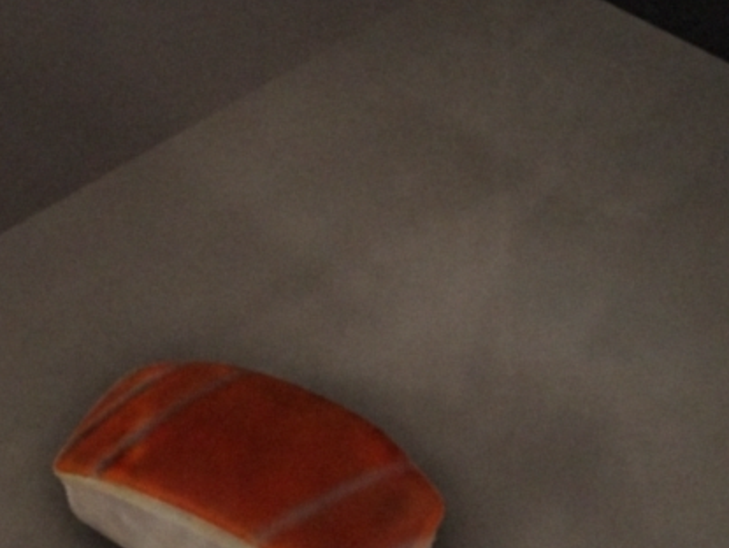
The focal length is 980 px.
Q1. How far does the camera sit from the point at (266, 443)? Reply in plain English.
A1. That's 5.7 in.

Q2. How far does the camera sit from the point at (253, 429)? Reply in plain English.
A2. Roughly 5.7 in from the viewpoint.

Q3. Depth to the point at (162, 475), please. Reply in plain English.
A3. The depth is 5.6 in.

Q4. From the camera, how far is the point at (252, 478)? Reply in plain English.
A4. Somewhere near 5.5 in.

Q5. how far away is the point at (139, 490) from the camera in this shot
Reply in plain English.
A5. 5.6 in.

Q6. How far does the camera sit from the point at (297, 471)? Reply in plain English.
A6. Around 5.6 in.

